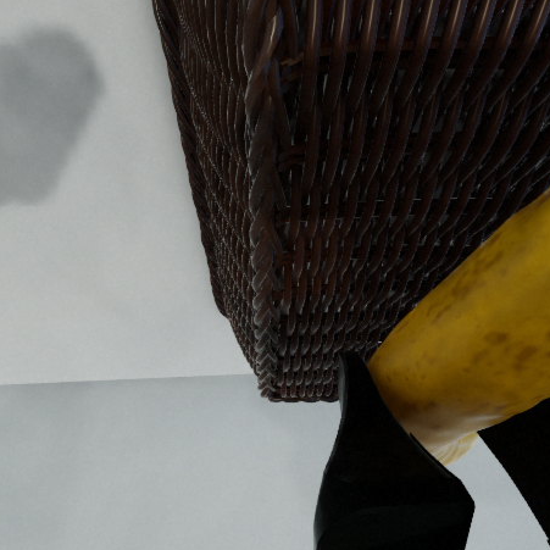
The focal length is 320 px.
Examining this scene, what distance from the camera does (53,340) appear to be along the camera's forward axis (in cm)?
30.9

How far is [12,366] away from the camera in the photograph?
1.120 ft

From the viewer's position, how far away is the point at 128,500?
0.33m

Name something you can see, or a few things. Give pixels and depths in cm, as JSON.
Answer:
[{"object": "dark brown woven basket", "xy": [249, 35], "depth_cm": 6.4}]

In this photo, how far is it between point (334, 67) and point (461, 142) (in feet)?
0.14

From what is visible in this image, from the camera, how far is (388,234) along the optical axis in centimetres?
11.2

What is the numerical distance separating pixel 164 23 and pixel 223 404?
0.38m

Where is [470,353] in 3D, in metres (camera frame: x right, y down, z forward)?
(0.042, 0.017, 0.069)

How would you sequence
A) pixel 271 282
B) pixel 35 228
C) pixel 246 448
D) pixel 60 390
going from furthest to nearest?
1. pixel 60 390
2. pixel 246 448
3. pixel 35 228
4. pixel 271 282

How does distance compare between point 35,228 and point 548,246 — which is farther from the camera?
point 35,228

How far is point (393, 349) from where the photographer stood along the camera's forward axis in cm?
9.1

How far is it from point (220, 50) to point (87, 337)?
0.30m

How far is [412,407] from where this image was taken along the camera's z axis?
8.8 cm

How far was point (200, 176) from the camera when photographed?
17.8 centimetres

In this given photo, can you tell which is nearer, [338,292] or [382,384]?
[382,384]

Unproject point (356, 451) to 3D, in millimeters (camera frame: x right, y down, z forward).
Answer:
(17, 36, 64)

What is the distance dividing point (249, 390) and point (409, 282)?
0.32m

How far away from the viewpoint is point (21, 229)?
0.21 metres
